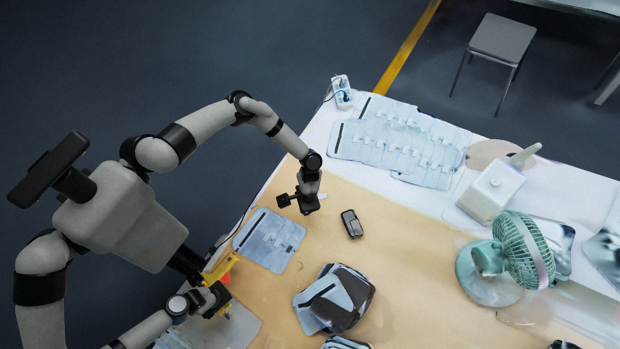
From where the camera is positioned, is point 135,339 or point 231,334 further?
point 231,334

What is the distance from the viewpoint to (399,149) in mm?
1517

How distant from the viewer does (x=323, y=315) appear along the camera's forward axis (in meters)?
1.195

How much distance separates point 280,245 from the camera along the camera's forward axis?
1.383 meters

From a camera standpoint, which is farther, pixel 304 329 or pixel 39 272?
pixel 304 329

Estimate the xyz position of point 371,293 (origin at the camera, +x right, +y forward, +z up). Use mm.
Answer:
(199, 1221, -384)

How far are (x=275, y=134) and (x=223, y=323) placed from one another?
0.670 m

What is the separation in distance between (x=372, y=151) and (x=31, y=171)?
1128 millimetres

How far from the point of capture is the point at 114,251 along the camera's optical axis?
972 millimetres

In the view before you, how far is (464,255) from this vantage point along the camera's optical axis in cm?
125.9

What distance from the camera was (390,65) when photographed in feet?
8.895

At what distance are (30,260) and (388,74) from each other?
7.871ft

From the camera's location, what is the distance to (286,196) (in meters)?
1.275

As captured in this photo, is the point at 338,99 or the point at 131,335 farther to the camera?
the point at 338,99

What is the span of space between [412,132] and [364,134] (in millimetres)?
197

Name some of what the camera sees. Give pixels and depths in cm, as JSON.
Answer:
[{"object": "panel", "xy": [320, 309], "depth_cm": 120.7}, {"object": "white container", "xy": [475, 204], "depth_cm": 127.7}, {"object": "green desk fan", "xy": [482, 266], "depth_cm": 104.8}]

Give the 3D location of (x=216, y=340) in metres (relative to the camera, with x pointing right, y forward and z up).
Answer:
(-0.310, 1.252, -0.549)

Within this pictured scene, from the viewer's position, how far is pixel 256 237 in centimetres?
140.6
